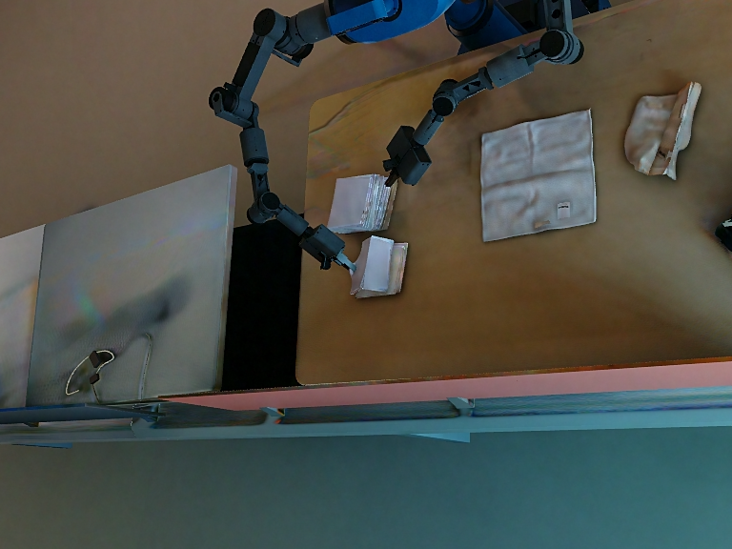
* **est. distance the white towel near (x=525, y=166) to the crumpled towel near (x=666, y=132):** 0.37 m
* **sensor-to-white towel near (x=525, y=166) distance:** 2.15 m
* **the point at (x=247, y=373) vs the crumpled towel near (x=666, y=132) nearer:** the crumpled towel near (x=666, y=132)
